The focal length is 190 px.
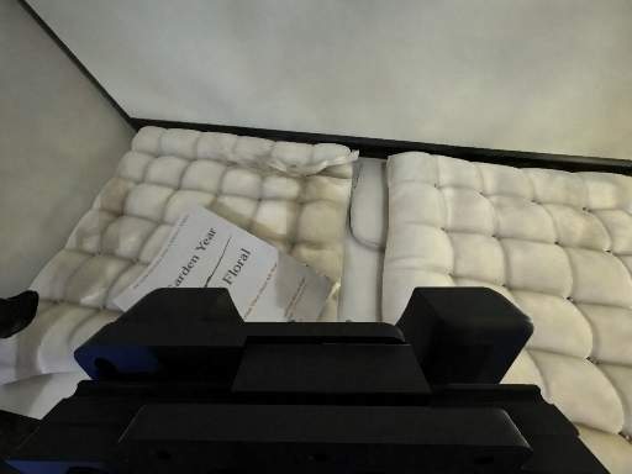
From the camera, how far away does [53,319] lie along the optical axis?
0.710 feet

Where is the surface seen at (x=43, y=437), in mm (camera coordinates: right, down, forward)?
(-40, 29, 28)

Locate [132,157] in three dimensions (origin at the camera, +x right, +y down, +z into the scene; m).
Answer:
(-0.314, -0.136, 0.331)

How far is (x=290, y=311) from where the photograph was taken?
203mm

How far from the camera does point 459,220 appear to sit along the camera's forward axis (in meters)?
0.273

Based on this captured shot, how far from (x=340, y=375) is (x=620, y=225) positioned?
0.461 meters

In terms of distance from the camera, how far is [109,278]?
0.802 feet

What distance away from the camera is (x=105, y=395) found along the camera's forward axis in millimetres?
33

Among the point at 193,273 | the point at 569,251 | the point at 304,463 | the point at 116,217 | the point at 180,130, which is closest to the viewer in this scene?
the point at 304,463

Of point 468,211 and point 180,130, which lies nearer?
point 468,211

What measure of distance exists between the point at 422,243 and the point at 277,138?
0.334 m

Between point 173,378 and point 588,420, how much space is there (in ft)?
1.121

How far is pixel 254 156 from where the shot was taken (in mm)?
317

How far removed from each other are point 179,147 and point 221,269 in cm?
26.0

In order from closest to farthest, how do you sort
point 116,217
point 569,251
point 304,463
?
point 304,463 < point 569,251 < point 116,217

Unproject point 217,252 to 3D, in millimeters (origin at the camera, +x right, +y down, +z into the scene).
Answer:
(-117, 18, 231)

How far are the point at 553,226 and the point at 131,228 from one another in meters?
0.584

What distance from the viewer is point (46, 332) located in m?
0.210

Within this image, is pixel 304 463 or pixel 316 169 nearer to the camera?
pixel 304 463

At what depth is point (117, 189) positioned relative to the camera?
307 millimetres

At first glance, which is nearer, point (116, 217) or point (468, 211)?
point (468, 211)

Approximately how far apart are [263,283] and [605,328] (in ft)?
1.229

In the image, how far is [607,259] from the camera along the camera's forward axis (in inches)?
9.21
